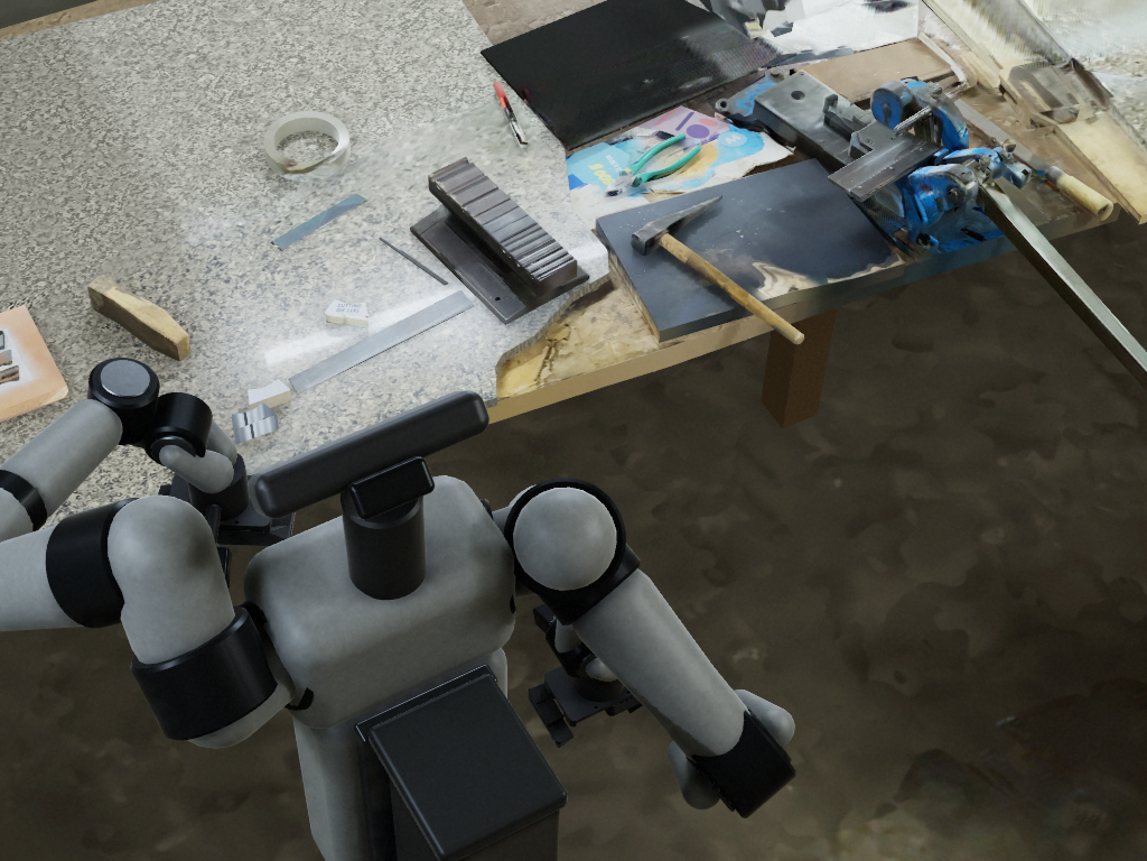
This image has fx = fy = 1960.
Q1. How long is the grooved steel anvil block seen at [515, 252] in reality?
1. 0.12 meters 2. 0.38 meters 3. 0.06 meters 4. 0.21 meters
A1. 4

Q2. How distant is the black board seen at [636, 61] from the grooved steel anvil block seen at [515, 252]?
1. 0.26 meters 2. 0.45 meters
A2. 2

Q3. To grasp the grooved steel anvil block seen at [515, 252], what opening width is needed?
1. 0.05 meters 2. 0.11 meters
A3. 2

